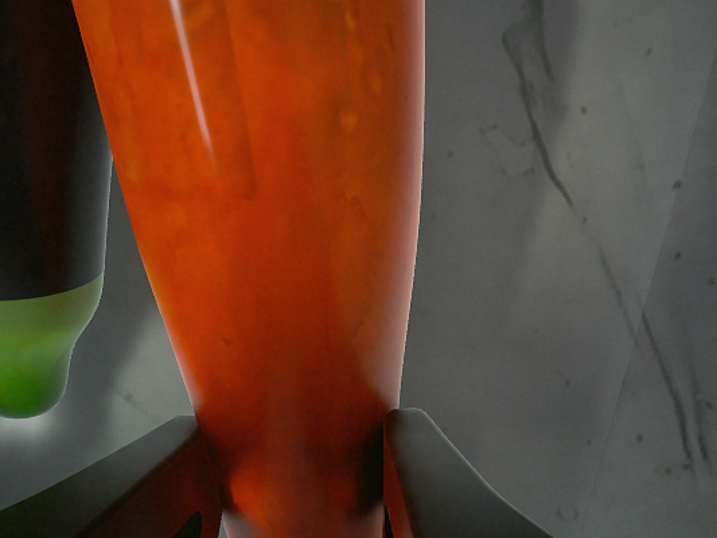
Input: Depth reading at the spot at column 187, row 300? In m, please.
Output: about 0.071 m
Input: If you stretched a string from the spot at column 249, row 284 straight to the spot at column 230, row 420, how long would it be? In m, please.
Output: about 0.020 m
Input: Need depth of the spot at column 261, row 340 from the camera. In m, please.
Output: about 0.070 m
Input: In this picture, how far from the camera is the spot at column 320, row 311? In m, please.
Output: about 0.069 m
